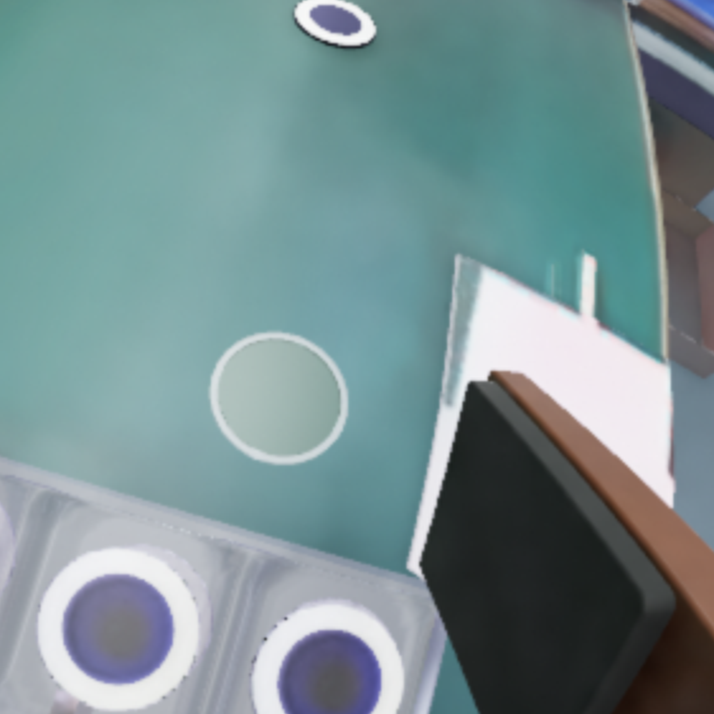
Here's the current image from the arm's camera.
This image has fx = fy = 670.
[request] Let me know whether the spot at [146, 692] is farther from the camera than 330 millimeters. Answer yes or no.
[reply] no
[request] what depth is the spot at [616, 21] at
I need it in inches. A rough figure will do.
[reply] 17
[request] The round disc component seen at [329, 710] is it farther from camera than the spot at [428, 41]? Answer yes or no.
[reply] no
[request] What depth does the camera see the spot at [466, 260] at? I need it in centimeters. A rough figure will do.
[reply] 27
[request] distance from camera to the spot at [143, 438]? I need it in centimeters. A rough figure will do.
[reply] 20
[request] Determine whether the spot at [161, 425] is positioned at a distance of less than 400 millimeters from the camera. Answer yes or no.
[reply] yes
